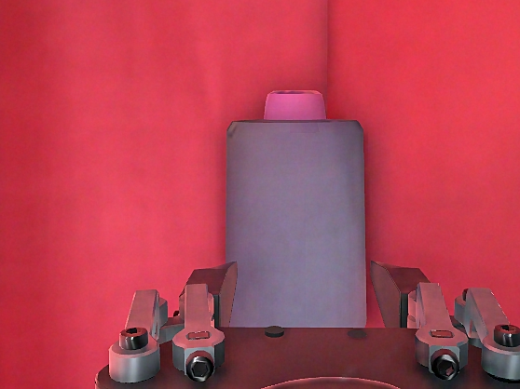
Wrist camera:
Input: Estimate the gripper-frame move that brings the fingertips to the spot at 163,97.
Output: 6.3cm left, then 7.0cm up, then 3.4cm forward.
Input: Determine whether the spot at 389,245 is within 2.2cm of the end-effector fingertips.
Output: No.
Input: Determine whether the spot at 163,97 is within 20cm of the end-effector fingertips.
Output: Yes.
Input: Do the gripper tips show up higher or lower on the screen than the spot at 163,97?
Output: Lower.
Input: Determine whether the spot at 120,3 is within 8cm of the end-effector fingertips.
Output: No.
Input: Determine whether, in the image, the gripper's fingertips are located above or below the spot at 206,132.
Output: Below.
